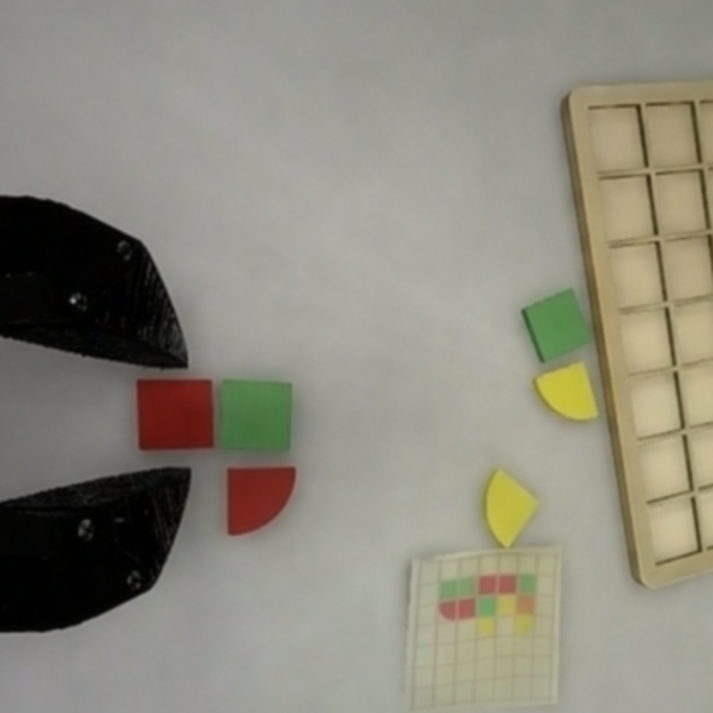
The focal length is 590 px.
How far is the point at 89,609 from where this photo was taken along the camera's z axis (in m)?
0.126

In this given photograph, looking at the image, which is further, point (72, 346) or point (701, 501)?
point (701, 501)

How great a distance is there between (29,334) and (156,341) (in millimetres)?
32

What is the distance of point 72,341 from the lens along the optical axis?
152 mm

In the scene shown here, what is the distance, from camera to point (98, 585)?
0.130m

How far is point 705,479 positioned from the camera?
0.258m

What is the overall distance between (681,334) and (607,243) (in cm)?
5.5

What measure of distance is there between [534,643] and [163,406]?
0.179m

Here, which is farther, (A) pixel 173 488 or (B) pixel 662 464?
(B) pixel 662 464

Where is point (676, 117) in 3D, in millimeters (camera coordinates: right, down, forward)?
(143, -105, 272)

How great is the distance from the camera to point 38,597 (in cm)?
11.1

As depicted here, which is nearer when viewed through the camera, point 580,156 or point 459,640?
point 459,640

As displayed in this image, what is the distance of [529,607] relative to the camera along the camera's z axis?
0.235 m

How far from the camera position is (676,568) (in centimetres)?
24.8

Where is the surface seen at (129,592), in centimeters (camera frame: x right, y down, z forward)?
(-5.5, 5.8, 14.1)

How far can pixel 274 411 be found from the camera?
0.219 m

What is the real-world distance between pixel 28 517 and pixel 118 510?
33 mm

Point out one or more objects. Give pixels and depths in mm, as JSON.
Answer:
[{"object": "pattern card", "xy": [493, 647], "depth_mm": 231}]
